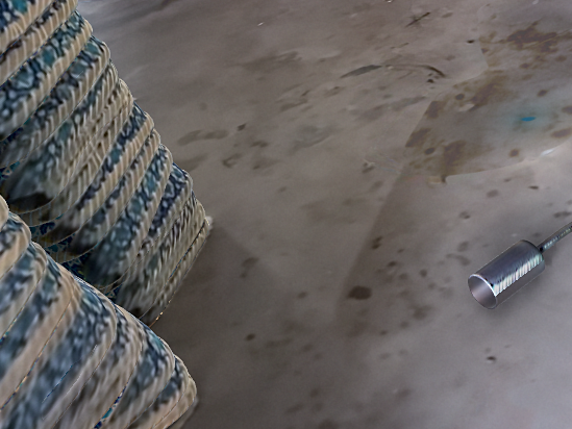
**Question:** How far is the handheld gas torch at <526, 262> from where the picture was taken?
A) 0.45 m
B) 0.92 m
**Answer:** B

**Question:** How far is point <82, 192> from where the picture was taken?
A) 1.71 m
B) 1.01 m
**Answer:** B

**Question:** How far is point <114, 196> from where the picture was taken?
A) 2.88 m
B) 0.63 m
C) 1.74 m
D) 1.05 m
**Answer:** D

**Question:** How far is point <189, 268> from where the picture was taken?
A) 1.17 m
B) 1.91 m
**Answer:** A

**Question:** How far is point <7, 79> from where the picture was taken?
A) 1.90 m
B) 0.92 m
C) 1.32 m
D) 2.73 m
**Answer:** B

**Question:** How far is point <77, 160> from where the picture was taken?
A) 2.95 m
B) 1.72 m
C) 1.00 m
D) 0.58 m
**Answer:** C

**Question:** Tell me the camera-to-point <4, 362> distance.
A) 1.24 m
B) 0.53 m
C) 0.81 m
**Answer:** C

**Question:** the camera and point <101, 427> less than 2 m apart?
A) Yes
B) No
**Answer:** A

